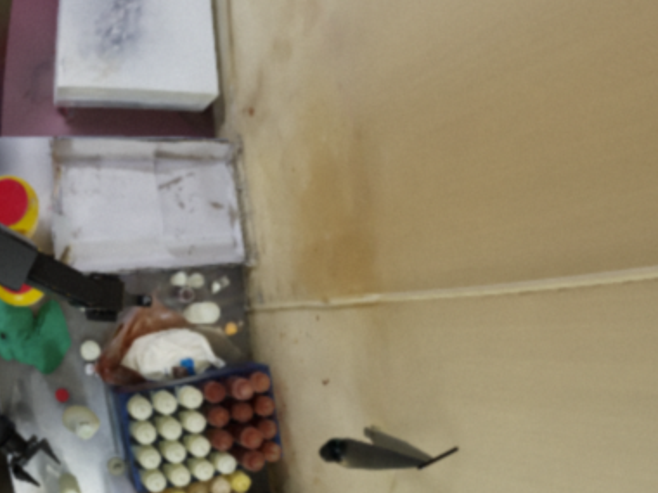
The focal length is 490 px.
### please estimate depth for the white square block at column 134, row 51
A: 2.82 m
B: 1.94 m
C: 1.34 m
C

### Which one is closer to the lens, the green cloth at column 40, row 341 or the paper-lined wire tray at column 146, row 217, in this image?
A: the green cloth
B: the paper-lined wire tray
A

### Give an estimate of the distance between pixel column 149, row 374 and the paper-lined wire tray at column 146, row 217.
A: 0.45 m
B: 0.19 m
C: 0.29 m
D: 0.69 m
A

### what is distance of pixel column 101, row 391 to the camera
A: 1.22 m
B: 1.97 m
A

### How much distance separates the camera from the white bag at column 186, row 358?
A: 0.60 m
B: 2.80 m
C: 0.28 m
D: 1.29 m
D

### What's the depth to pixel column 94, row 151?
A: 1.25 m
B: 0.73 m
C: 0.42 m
A

